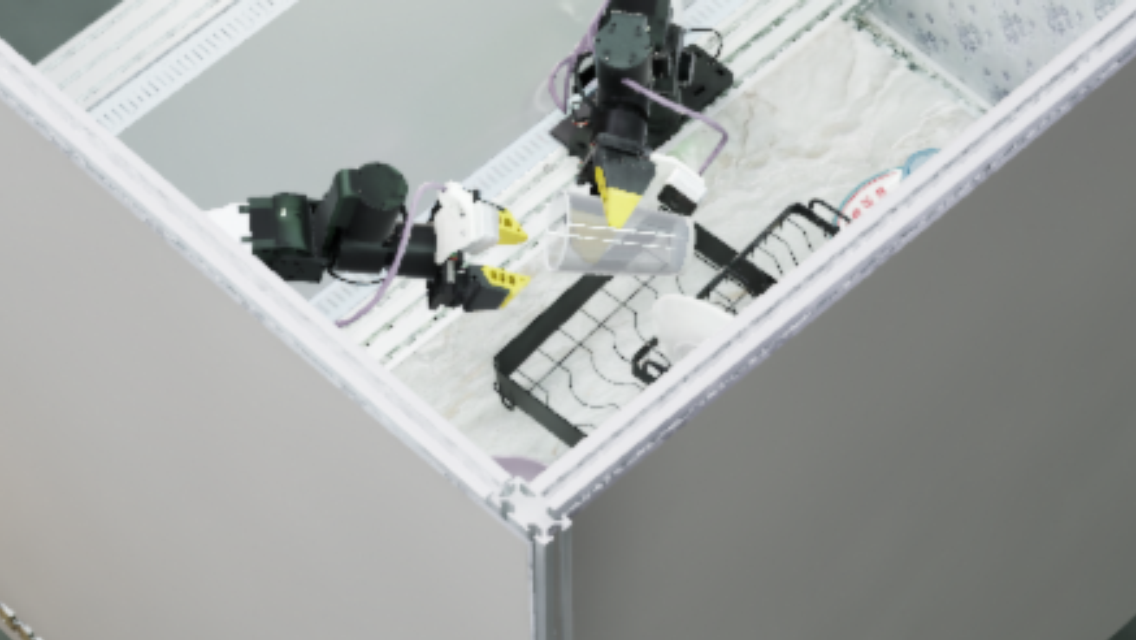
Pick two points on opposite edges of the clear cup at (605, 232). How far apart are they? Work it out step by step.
Physical size ≈ 15.5 cm
Endpoints: (545, 230), (694, 237)
Size in the image = √((694 − 545)² + (237 − 230)²) = 149 px
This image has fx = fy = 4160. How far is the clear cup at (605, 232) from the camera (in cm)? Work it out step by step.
Depth = focal length × physical size ÷ size in the image = 4160 × 15.5 ÷ 149 = 432.8 cm
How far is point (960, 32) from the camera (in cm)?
464.2
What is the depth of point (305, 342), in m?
3.269
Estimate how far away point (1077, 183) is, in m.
3.456
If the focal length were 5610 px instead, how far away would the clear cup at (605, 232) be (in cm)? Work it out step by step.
Depth = focal length × physical size ÷ size in the image = 5610 × 15.5 ÷ 149 = 583.6 cm
